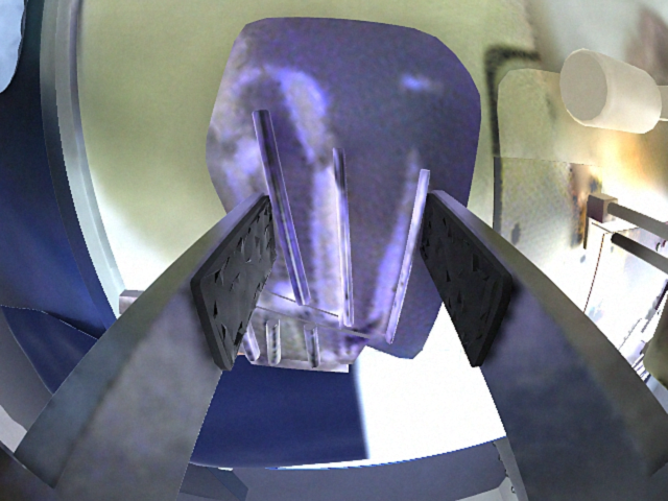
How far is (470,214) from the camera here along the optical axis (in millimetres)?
67

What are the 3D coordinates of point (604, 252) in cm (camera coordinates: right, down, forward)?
(19.5, 0.1, 14.5)

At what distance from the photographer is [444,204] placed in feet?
0.252

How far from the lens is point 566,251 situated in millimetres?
146

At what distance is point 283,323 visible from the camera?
0.108 m

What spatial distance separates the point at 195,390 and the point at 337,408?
0.551 ft

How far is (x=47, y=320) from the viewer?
0.583ft

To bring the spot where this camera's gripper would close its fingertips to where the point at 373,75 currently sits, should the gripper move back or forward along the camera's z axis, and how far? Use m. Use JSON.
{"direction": "back", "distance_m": 0.017}

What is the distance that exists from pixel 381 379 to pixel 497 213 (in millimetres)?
122

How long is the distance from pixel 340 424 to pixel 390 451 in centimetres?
6.6

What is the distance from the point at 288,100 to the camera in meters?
0.080

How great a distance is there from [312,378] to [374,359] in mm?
40

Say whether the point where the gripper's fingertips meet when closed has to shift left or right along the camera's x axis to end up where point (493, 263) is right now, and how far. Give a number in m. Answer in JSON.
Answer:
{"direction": "right", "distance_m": 0.023}

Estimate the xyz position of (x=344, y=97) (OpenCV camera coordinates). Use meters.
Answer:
(0.003, -0.046, 0.079)

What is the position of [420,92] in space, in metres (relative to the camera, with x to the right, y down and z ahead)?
(0.026, -0.049, 0.078)

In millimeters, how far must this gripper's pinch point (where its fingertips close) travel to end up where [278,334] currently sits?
50

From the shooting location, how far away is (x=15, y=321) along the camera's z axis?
7.21 inches

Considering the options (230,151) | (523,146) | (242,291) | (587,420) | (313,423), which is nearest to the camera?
(587,420)

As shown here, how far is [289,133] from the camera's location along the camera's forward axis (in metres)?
0.084

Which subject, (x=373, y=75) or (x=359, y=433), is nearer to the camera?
(x=373, y=75)

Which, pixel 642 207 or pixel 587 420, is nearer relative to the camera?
pixel 587 420

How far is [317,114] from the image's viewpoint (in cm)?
8.2

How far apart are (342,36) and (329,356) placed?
0.116 m

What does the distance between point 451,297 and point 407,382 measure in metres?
0.135

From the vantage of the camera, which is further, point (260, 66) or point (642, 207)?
point (642, 207)

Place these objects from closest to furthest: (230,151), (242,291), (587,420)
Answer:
(587,420), (242,291), (230,151)

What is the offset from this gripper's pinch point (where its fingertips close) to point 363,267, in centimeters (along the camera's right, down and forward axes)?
(0.6, 1.4, 0.7)
